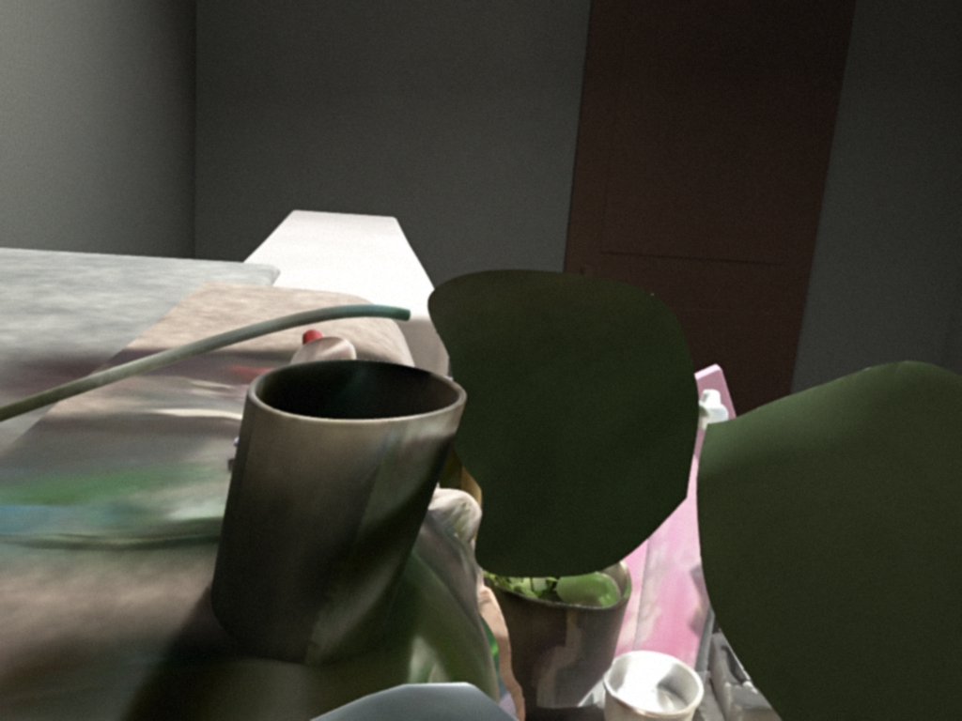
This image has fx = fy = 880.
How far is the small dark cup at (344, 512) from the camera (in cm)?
19.8
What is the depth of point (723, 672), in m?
0.67
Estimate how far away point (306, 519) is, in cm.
18.6
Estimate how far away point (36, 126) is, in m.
1.25
